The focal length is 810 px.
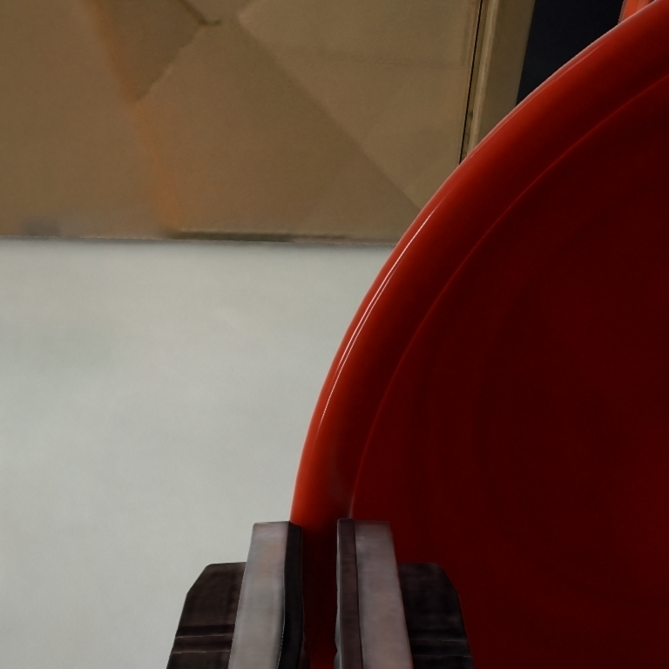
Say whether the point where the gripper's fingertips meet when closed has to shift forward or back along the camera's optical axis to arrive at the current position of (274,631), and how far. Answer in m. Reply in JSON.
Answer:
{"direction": "back", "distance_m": 0.025}

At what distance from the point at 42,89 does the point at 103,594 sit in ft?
1.794

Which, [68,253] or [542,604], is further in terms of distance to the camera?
[68,253]

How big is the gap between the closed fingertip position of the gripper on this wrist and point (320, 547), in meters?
0.009

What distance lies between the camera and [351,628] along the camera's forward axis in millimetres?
81

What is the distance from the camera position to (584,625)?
16.6 cm

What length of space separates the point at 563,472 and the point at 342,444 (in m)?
0.076

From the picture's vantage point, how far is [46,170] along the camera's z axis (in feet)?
3.164

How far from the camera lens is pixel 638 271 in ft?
0.467

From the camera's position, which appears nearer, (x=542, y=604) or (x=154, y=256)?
(x=542, y=604)

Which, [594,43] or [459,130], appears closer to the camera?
[594,43]

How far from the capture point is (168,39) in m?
0.853

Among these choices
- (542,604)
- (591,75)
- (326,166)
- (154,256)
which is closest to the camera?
(591,75)

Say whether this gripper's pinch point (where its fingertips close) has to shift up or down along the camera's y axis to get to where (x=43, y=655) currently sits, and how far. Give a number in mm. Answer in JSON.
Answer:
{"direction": "down", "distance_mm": 240}

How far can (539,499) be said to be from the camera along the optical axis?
15.8 centimetres

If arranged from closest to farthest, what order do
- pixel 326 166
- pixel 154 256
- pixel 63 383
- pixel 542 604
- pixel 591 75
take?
pixel 591 75, pixel 542 604, pixel 63 383, pixel 326 166, pixel 154 256

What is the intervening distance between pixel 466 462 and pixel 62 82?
860 millimetres

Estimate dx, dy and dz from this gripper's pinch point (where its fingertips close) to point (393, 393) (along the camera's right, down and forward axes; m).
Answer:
(0.010, -0.023, 0.017)

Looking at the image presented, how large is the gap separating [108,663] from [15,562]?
0.138 m

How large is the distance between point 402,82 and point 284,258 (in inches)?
10.75

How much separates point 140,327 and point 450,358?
2.763ft

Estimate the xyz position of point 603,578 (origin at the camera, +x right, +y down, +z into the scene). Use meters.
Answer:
(0.055, 0.050, 0.166)

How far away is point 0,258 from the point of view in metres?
1.027

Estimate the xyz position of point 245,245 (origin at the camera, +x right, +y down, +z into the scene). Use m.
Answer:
(-0.116, -0.116, 1.050)

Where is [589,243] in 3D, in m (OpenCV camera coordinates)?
(0.044, -0.016, 0.140)

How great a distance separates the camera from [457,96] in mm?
887

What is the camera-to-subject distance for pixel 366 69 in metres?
0.868
